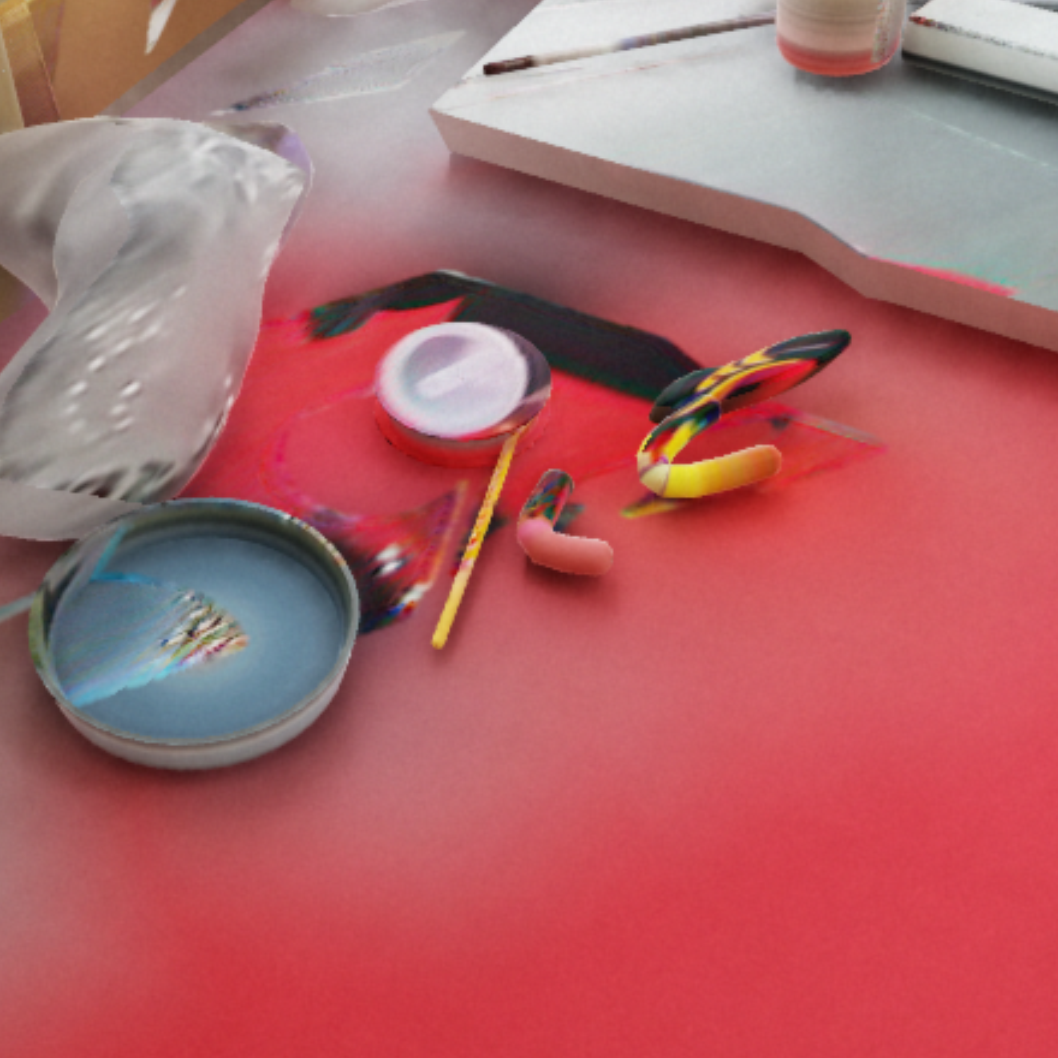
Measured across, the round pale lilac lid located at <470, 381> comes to 8.7 cm.
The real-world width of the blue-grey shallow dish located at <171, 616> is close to 14.5 cm.
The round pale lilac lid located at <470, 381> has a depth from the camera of 93.6 cm.
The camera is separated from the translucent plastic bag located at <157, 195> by 89.2 cm.
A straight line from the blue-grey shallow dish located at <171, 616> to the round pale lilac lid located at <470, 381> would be 20.3 cm long.
